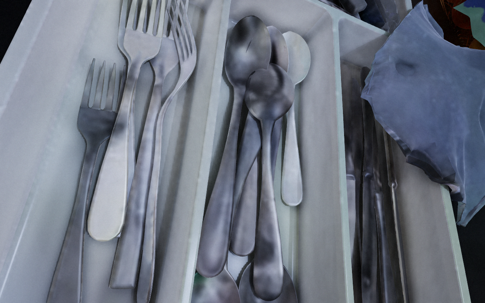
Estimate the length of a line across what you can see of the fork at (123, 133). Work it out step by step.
Physical size ≈ 14.2 cm
Edge pixels: (102, 241), (144, 33)
Size in pixels = √((144 - 102)² + (241 - 33)²) = 212 px
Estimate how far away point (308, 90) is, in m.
0.230
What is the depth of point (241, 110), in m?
0.213
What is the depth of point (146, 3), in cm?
19.7
